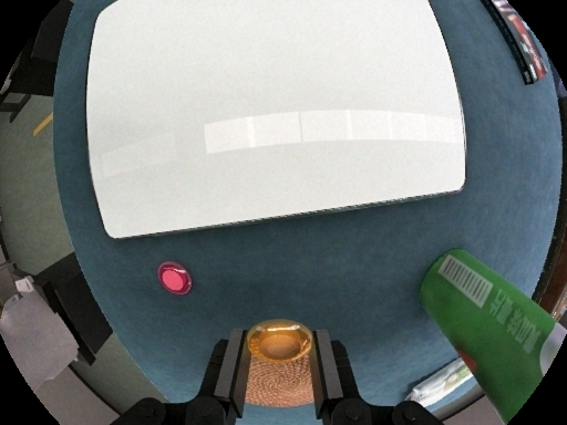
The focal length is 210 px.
- Find the depth of the spot at pixel x=274, y=420.
- 22.9 cm.
- Find the depth of the spot at pixel x=431, y=125.
- 11.3 cm.
- Find the depth of the spot at pixel x=374, y=63.
- 10.4 cm.
- Find the depth of the spot at pixel x=153, y=280.
- 15.4 cm.
- Find the depth of the spot at pixel x=115, y=120.
- 11.1 cm.
